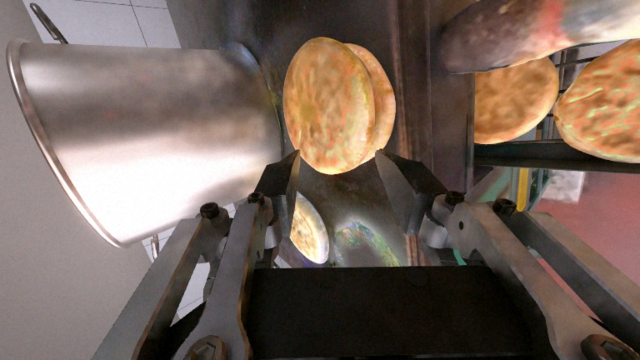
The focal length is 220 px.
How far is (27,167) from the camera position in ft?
3.805

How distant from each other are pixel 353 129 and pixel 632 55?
0.270 meters

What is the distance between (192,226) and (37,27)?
1965mm

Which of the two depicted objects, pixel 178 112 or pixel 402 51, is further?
pixel 178 112

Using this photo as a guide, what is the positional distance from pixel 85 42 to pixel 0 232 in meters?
1.116

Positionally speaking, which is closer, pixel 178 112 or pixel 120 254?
pixel 178 112

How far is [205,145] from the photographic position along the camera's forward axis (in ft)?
0.931

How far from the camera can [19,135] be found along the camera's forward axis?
1131 mm

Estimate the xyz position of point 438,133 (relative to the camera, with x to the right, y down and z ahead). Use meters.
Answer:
(0.119, -0.046, 0.215)

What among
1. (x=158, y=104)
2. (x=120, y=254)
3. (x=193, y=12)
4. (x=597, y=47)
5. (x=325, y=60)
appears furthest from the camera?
(x=120, y=254)

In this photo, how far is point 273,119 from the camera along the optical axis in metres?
0.339

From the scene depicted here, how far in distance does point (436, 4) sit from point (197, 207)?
0.368m

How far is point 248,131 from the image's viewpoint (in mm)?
317

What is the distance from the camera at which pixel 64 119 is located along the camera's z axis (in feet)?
0.685

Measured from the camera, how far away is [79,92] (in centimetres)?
21.9

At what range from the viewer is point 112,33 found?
1.286m

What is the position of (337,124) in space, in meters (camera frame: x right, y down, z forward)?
(0.015, -0.045, 0.175)
